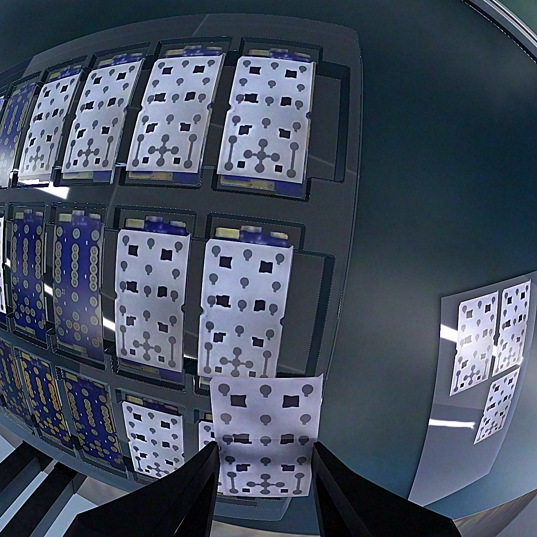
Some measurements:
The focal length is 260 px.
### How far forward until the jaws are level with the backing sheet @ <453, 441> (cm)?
5.4 cm

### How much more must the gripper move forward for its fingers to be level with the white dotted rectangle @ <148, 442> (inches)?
1.7 in

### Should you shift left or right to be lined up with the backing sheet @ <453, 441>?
right

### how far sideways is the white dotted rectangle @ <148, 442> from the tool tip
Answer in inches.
left: 3.3 in

